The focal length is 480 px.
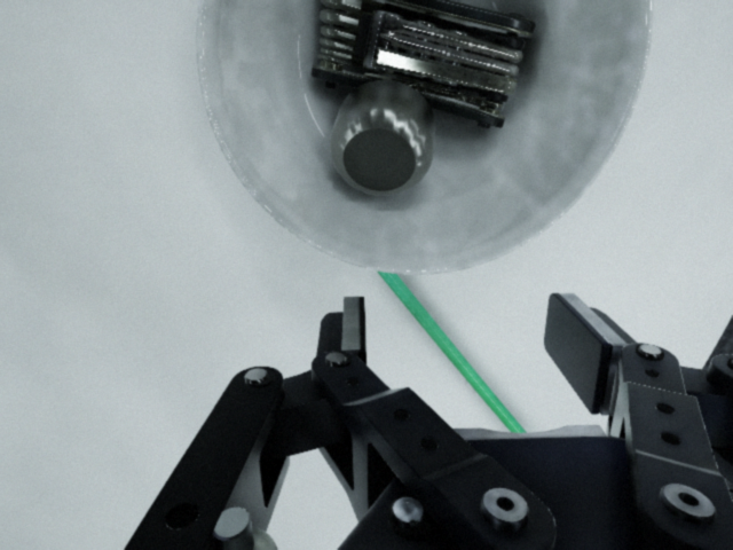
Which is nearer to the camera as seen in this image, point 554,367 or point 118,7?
point 118,7

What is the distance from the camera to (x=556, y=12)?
0.194 metres

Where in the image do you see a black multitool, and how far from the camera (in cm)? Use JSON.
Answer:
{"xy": [428, 49], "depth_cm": 19.0}

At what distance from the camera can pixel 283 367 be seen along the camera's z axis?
0.296 m

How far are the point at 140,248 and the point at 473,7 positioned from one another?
205 mm

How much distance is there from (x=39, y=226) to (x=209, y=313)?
10.0 cm

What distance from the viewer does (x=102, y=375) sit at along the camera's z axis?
0.970ft

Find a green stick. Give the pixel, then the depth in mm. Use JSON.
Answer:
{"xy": [406, 293], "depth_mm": 271}

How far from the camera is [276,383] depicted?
10.9 cm

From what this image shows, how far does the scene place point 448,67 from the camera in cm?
19.4

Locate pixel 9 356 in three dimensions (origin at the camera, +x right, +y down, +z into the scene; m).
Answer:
(-0.215, 0.049, 0.290)

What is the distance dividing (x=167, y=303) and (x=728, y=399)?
0.260 m

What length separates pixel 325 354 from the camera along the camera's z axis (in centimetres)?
11.9

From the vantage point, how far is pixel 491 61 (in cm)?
19.7

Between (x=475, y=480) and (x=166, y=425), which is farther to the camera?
(x=166, y=425)

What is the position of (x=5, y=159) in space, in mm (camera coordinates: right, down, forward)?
(-185, -59, 247)

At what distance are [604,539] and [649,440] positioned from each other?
0.020 metres

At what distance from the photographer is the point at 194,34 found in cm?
22.7
